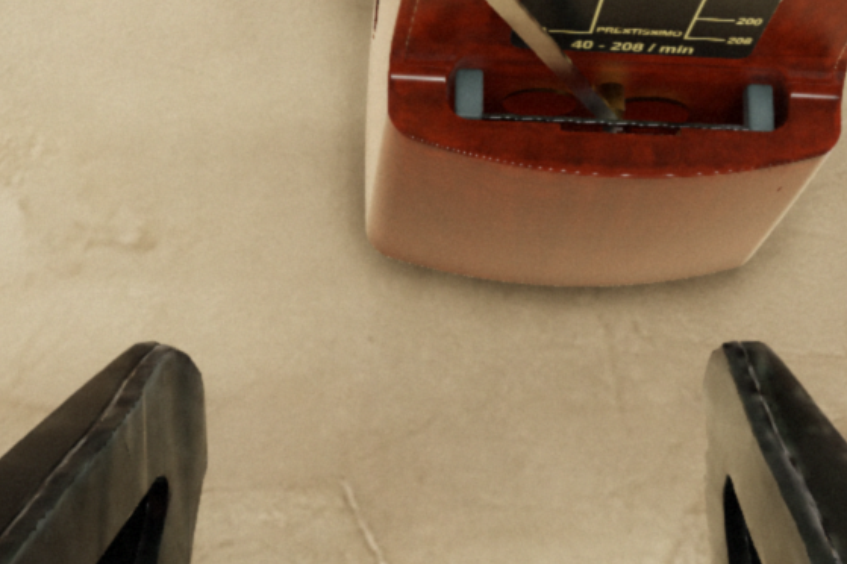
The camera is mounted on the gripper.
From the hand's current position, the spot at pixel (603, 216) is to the right.
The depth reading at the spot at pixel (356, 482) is 217 mm.
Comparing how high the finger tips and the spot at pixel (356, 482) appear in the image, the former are higher.
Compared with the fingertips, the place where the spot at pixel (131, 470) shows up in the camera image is lower.
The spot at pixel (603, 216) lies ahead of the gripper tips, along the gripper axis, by 68 mm.
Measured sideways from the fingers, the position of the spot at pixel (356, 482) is 30 mm left.
